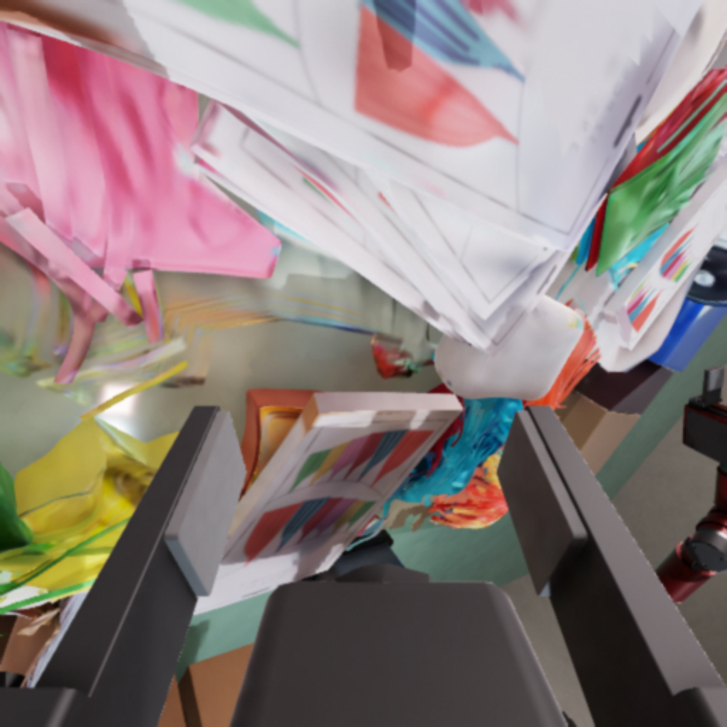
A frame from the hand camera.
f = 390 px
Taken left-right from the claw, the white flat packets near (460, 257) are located 5.5cm right.
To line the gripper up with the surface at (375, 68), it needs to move 0.2cm right.
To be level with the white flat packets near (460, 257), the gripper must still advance 14.3cm.
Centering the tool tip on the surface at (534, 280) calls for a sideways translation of 12.6cm right.
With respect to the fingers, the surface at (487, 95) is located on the right.
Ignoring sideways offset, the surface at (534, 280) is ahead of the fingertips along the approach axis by 19.4cm.
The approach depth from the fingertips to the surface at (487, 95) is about 12.7cm.
